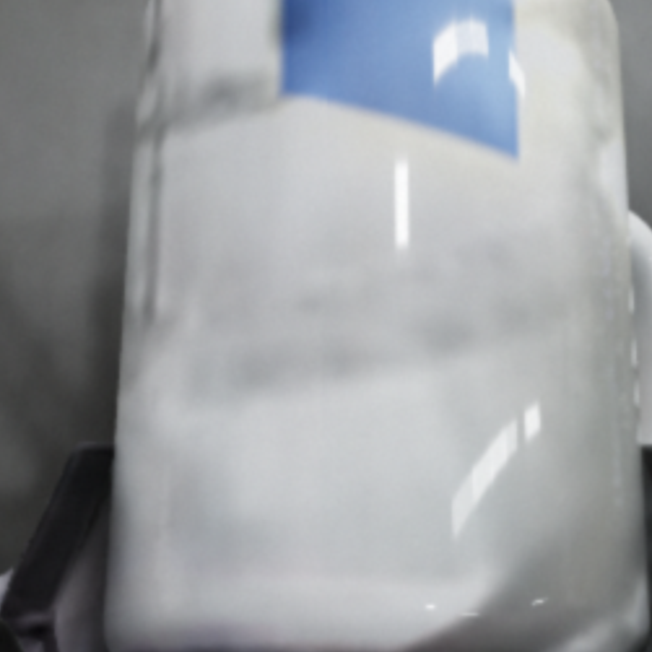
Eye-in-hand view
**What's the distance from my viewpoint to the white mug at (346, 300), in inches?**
~4.8 inches

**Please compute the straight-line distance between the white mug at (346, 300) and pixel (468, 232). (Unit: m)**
~0.017 metres

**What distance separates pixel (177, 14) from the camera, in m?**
~0.149 metres

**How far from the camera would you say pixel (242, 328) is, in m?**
~0.125 metres

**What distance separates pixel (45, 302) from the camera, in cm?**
~20.6 centimetres

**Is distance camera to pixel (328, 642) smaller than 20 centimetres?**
Yes

